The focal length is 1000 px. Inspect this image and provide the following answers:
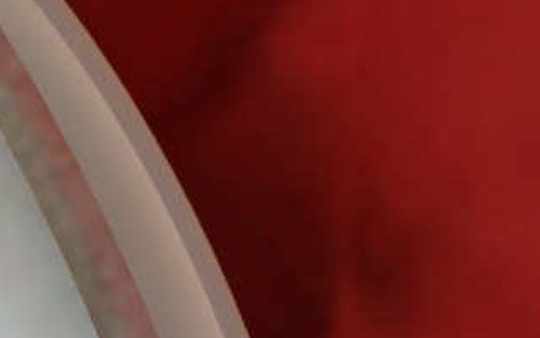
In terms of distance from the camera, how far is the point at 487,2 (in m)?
0.096

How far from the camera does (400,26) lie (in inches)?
4.02

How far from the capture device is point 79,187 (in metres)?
0.064

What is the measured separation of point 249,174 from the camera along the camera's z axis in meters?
0.119

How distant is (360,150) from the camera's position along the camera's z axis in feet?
0.359

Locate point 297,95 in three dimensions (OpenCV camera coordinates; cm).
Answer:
(0.3, -0.8, 11.1)

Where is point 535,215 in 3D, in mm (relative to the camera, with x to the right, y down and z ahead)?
(26, 5, 101)

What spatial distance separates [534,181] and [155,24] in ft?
0.141

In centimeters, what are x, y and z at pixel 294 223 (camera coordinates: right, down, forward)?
(0.3, 0.6, 11.7)

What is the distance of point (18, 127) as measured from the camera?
0.208 ft

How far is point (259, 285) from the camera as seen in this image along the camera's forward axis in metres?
0.123

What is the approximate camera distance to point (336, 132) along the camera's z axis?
4.34 inches

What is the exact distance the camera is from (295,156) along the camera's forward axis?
114mm
